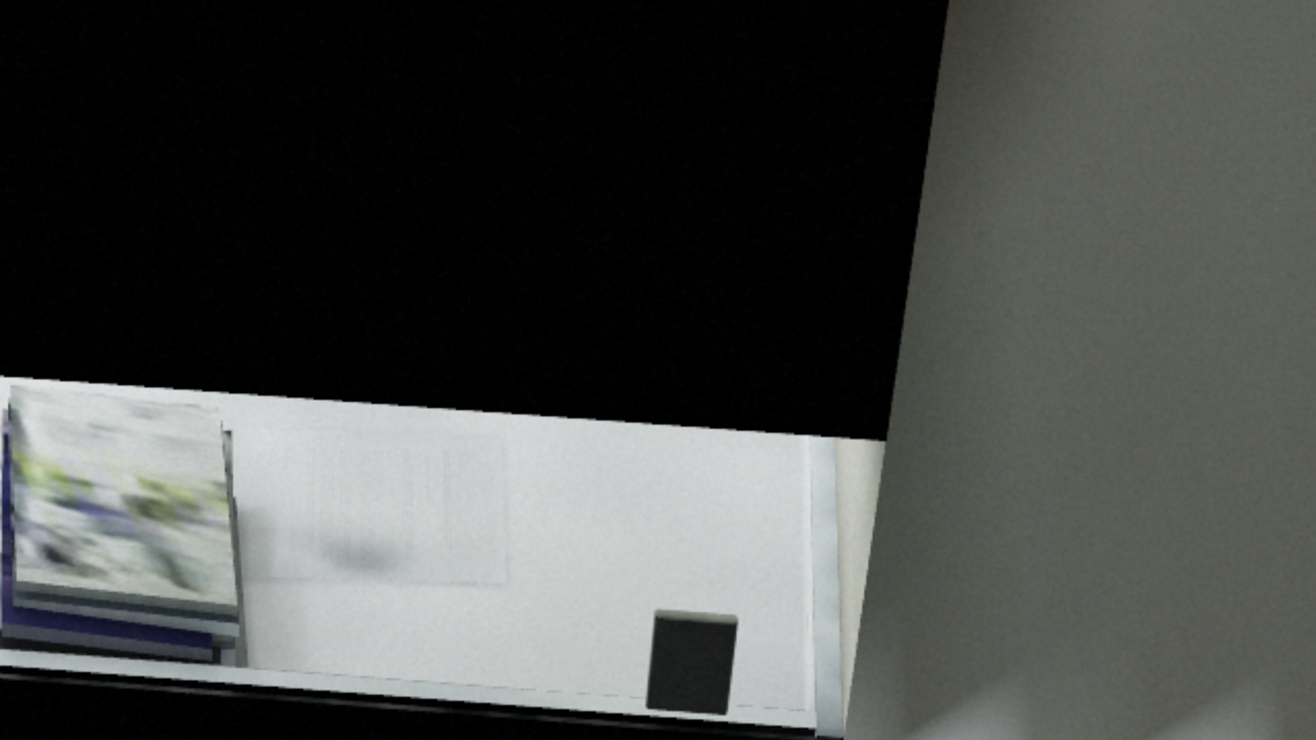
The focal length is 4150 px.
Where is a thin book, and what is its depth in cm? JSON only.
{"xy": [93, 518], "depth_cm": 398.1}
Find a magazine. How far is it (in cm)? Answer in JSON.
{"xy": [130, 642], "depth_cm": 389.3}
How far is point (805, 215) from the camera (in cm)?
345.9
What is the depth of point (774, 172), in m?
3.435
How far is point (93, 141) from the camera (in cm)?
348.1
